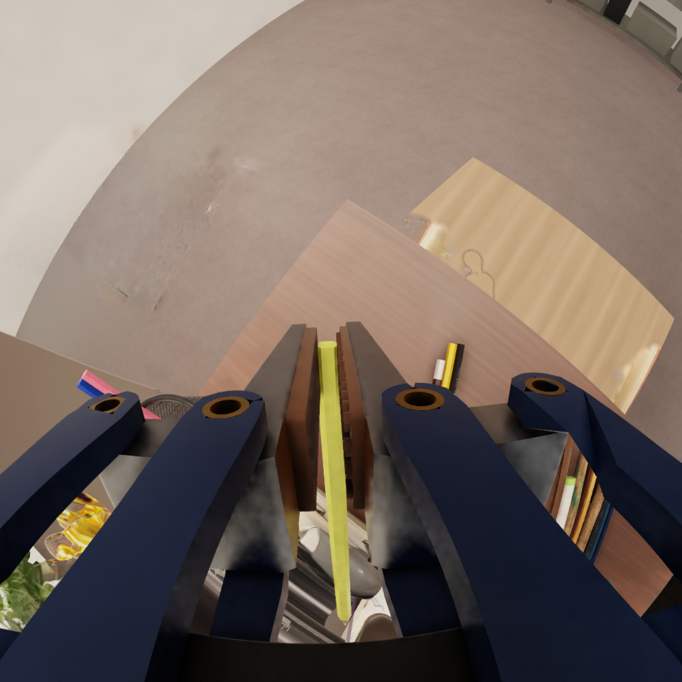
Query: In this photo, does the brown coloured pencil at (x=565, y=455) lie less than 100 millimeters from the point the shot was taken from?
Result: No.
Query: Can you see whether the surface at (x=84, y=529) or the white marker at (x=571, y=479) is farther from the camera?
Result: It's the white marker at (x=571, y=479).
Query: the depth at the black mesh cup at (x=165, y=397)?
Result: Estimated at 203 millimeters.
